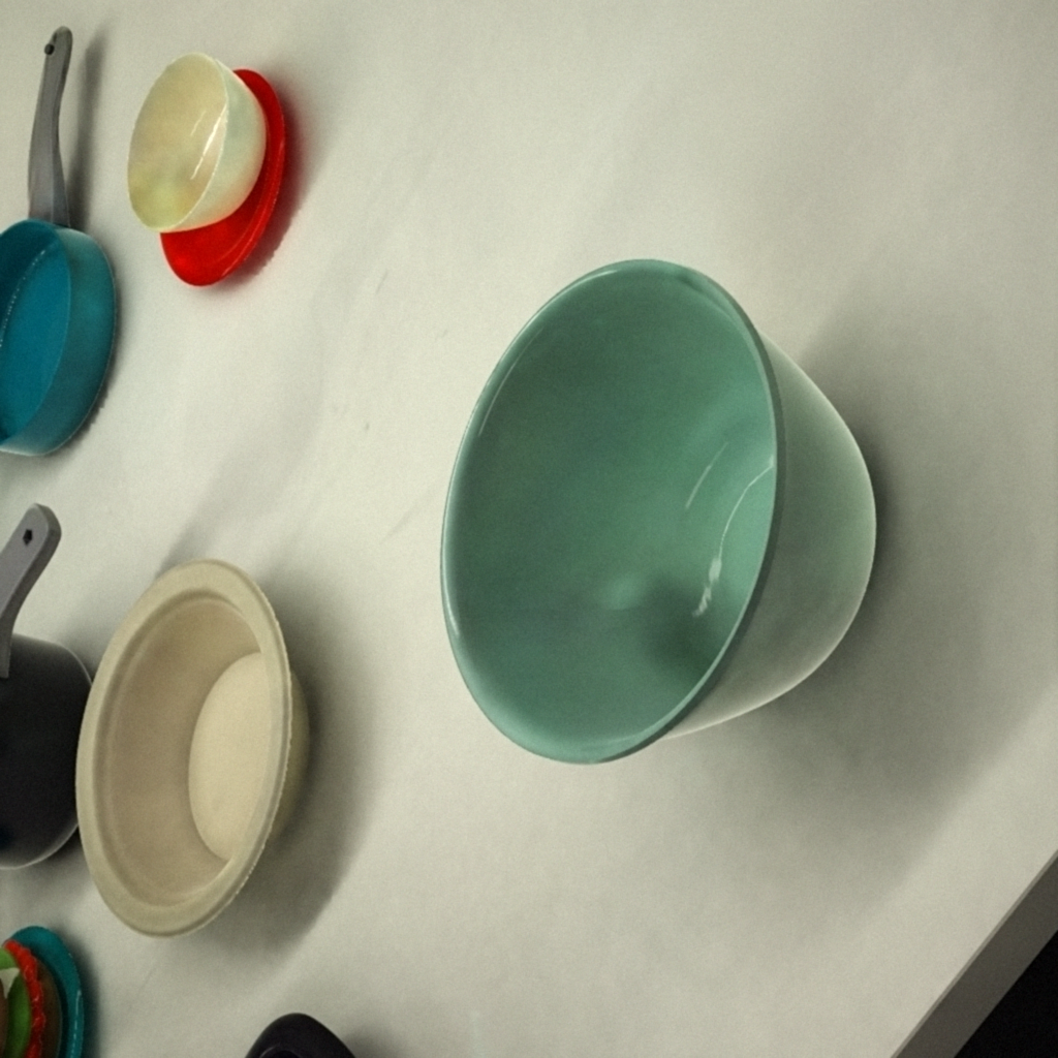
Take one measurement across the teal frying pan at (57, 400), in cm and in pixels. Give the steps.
Actual size ≈ 21.1 cm
Opposite edges: (57, 28), (57, 448)
Size in the image = 448 − 28 = 420 px
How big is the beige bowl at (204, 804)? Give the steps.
Actual size ≈ 15.8 cm
Opposite edges: (151, 937), (234, 565)
Size in the image = √((234 − 151)² + (937 − 565)²) = 381 px
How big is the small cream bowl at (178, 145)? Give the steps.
Actual size ≈ 7.7 cm
Opposite edges: (168, 232), (224, 65)
Size in the image = √((224 − 168)² + (232 − 65)²) = 176 px
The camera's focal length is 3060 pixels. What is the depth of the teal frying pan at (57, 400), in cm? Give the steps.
Depth = focal length × actual size ÷ size in the image = 3060 × 21.1 ÷ 420 = 153.7 cm
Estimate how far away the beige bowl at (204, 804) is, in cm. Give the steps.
Depth = focal length × actual size ÷ size in the image = 3060 × 15.8 ÷ 381 = 126.9 cm
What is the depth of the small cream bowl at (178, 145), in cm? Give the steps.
Depth = focal length × actual size ÷ size in the image = 3060 × 7.7 ÷ 176 = 133.9 cm
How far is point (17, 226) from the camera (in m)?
1.487
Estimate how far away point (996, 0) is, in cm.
102.9
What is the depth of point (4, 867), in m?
1.401
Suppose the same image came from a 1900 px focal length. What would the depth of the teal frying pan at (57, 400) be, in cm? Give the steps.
Depth = focal length × actual size ÷ size in the image = 1900 × 21.1 ÷ 420 = 95.5 cm
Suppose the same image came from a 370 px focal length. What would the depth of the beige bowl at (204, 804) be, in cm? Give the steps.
Depth = focal length × actual size ÷ size in the image = 370 × 15.8 ÷ 381 = 15.3 cm
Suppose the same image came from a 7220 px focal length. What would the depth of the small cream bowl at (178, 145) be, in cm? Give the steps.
Depth = focal length × actual size ÷ size in the image = 7220 × 7.7 ÷ 176 = 315.9 cm
